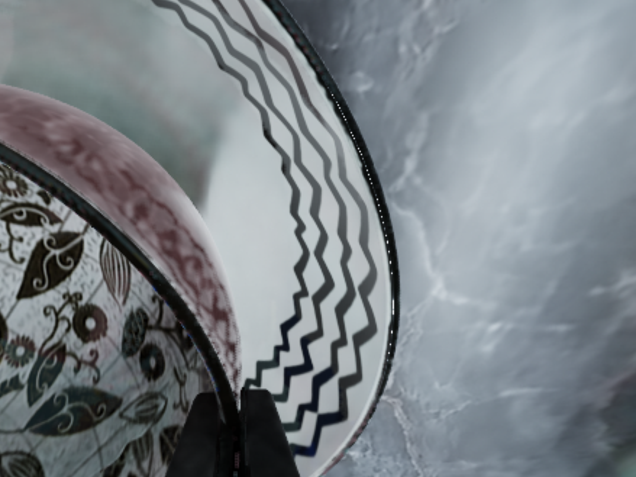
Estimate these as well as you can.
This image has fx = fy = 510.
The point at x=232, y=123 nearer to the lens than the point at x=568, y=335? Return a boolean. True
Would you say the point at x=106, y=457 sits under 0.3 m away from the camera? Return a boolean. True
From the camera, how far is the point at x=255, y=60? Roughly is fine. The depth is 0.09 m.
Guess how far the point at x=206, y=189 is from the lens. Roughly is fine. Around 0.14 m.
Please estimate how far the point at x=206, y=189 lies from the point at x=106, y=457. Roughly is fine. 0.07 m or so.
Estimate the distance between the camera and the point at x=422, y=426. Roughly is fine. About 0.19 m.
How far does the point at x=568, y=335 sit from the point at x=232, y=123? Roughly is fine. About 0.12 m, straight-line.
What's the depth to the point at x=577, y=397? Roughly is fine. The depth is 0.18 m.
